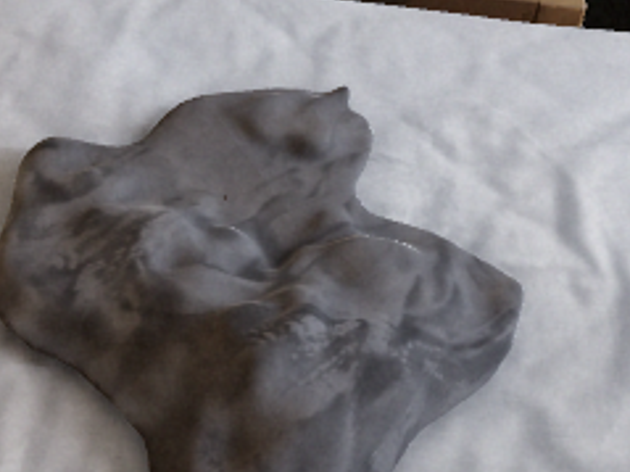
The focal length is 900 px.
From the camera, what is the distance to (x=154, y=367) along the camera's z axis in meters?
0.481

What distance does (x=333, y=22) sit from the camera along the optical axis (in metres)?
0.739

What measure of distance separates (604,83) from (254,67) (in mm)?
268

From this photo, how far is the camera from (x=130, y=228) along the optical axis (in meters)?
0.527

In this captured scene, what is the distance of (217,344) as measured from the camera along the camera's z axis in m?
0.465

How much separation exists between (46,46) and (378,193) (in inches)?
11.16

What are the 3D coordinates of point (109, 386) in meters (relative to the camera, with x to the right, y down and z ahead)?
(-0.113, 0.083, 0.487)

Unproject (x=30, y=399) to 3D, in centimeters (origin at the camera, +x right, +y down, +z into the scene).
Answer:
(-15.8, 9.0, 48.8)

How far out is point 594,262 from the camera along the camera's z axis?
584mm

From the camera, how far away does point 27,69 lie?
66.3 centimetres

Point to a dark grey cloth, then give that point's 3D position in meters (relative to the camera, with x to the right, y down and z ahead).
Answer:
[199,320], at (-0.063, 0.045, 0.480)

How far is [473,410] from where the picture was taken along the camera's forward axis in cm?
50.7

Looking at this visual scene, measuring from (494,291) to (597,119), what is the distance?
20.8 centimetres

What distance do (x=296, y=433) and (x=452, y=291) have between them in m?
0.138

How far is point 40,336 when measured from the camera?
50.1 cm
